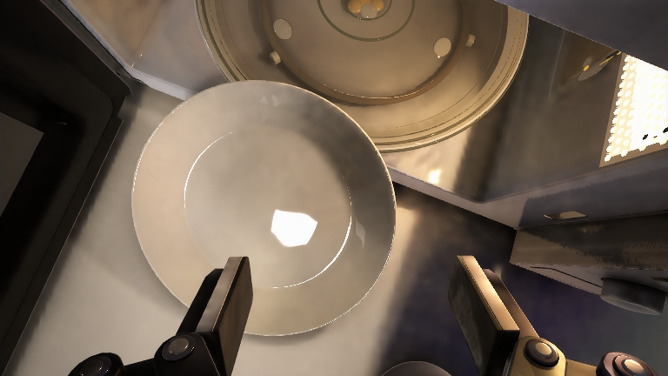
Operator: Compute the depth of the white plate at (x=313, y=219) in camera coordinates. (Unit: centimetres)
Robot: 26.2
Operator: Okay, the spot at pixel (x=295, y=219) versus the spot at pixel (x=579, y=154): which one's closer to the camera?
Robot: spot at pixel (x=579, y=154)
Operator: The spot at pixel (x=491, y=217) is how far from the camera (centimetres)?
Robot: 29.3
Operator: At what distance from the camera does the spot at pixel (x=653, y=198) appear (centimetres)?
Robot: 16.8
